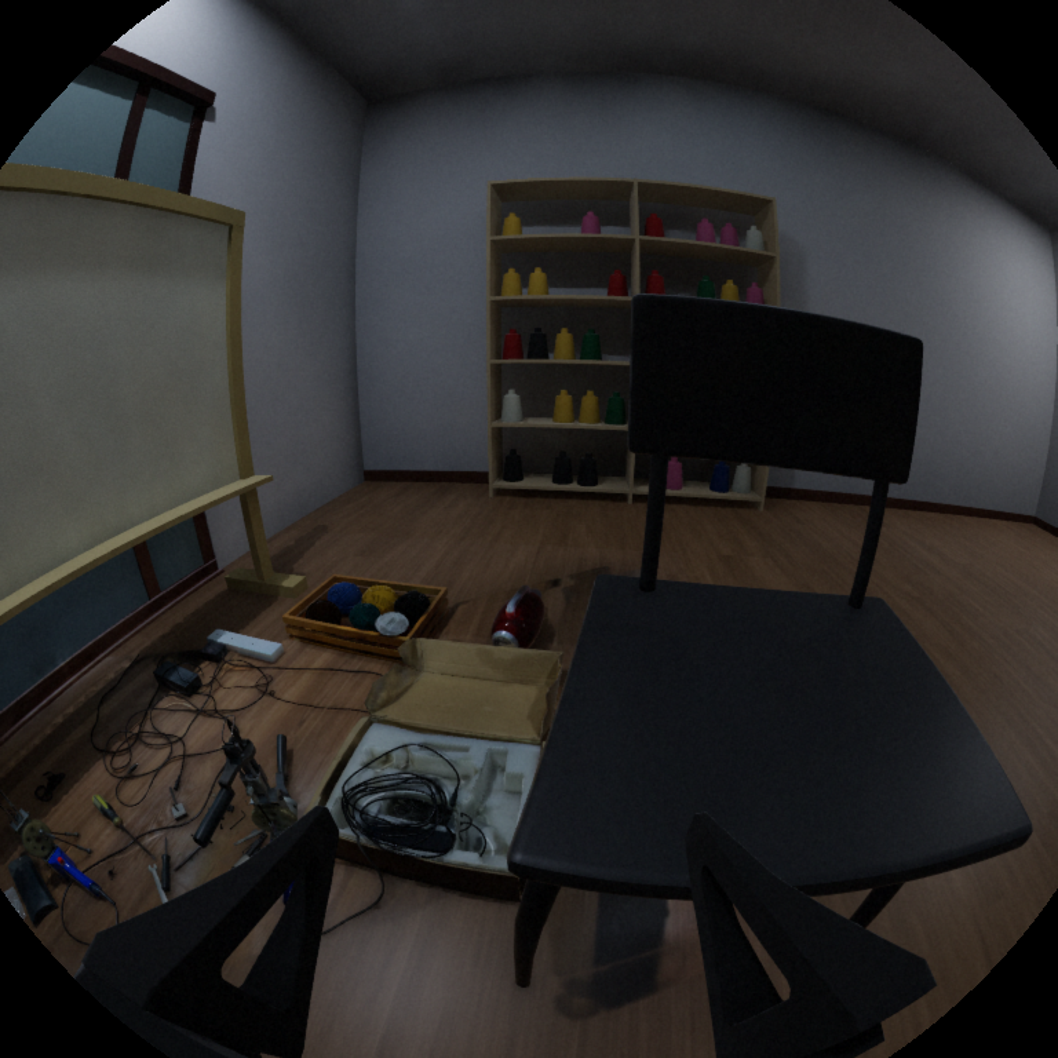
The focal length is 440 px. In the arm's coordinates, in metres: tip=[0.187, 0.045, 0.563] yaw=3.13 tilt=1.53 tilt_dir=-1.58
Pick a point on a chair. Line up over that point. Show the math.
Chair: pixel (787, 679)
Where the gripper would land: (525, 1025)
Gap right in the picture ≈ 0.256 m
Gap up in the picture ≈ 0.226 m
Picture right, in the arm's axes = (cos(yaw), sin(yaw)) = (cos(3.13), sin(3.13)) = (-1.000, 0.012)
Picture up, in the arm's axes = (-sin(yaw), cos(yaw)) = (-0.012, -1.000)
Move = gap right × picture right + gap up × picture up = 0.256 × (-1.000, 0.012) + 0.226 × (-0.012, -1.000) = (-0.259, -0.223) m
New position = tip + move = (0.187, 0.045) + (-0.259, -0.223) = (-0.072, -0.178) m
Distance to move = √((-0.259)² + (-0.223)²) = 0.342 m
Lined up before the move (within 0.02 m)? 0.342 ≥ 0.02, so no
